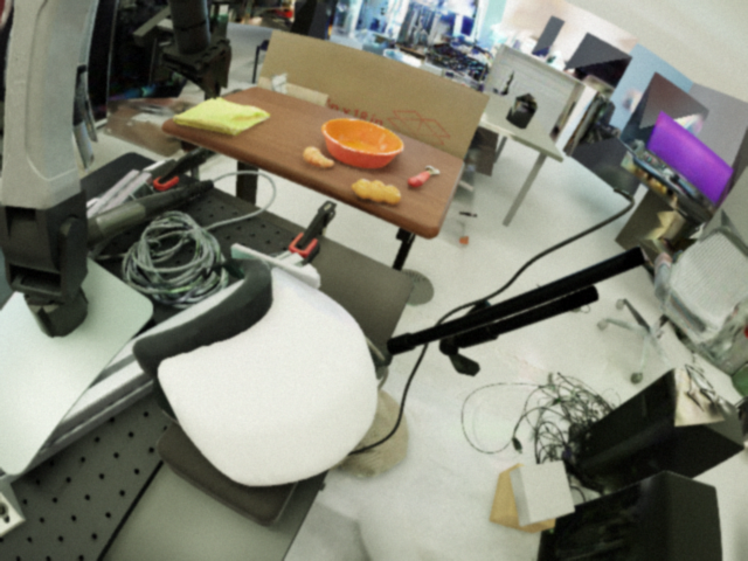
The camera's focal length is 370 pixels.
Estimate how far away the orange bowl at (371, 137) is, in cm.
67.2
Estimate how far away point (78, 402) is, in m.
0.227
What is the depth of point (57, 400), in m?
0.217
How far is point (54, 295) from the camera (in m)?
0.227
